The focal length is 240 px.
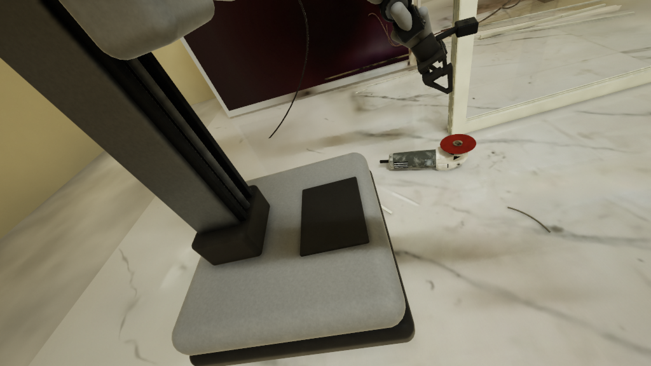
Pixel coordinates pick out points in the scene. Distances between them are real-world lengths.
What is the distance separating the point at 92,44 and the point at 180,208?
0.278 metres

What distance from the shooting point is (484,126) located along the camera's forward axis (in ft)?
2.936

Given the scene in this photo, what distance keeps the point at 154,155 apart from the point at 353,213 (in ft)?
1.270

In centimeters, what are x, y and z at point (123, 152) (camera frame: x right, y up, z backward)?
(-31.4, 4.7, -37.8)

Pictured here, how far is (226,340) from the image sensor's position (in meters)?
0.453

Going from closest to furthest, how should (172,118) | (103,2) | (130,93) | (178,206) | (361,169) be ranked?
(103,2)
(130,93)
(172,118)
(178,206)
(361,169)

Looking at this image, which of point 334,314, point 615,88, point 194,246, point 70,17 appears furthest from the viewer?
point 615,88

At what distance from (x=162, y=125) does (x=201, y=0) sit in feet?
0.584

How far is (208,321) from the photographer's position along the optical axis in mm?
472

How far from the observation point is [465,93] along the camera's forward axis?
2.639ft

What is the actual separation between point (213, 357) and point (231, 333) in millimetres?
120

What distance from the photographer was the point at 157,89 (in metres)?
0.362

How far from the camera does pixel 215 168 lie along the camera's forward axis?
0.462m

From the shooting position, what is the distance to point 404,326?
446 mm

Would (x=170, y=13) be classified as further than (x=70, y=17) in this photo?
No

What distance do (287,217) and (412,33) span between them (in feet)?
1.662

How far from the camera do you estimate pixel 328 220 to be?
552mm

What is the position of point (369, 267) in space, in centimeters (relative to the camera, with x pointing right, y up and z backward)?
(8.2, -15.8, -45.2)

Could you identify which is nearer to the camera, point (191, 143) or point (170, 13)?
point (170, 13)

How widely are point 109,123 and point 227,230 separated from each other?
26.8 centimetres

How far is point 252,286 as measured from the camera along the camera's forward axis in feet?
1.631

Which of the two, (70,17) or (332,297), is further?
(332,297)

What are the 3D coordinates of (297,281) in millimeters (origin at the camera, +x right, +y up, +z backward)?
(-54, -192, -475)
